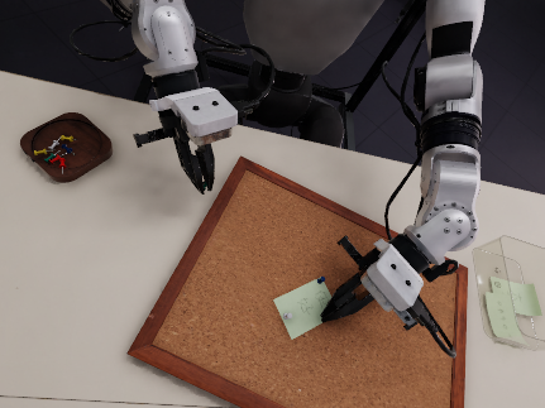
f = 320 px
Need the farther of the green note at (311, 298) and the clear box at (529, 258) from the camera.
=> The clear box.
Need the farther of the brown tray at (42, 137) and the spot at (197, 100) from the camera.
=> The brown tray at (42, 137).
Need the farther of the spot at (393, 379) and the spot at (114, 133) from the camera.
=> The spot at (114, 133).
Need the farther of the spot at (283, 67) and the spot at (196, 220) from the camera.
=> The spot at (283, 67).
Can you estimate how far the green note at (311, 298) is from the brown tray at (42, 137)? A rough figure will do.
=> 16 inches.
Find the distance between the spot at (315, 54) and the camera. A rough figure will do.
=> 21 inches.
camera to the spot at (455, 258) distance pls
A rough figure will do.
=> 21 inches.
